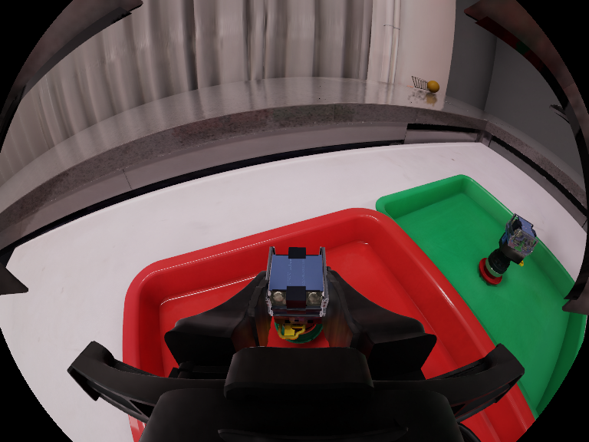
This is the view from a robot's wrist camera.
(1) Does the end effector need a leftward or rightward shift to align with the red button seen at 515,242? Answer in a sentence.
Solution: Aligning the TCP with the red button seen at 515,242 requires a shift to the right.
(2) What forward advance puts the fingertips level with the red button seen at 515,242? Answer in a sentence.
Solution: The axial distance from the jaws to the red button seen at 515,242 is 0.5 inches.
